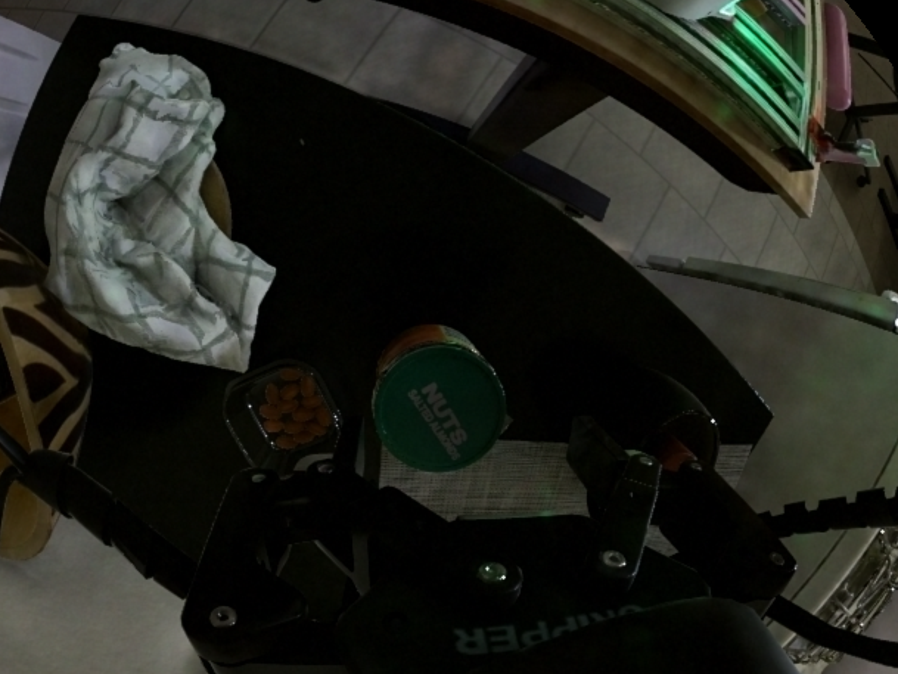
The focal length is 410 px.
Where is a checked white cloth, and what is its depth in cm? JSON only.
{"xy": [143, 292], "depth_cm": 23.8}
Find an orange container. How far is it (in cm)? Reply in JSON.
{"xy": [416, 341], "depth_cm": 26.4}
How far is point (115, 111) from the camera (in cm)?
17.5
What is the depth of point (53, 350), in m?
0.202
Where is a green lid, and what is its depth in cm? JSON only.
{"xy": [425, 422], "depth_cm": 26.0}
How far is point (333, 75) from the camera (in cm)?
84.0
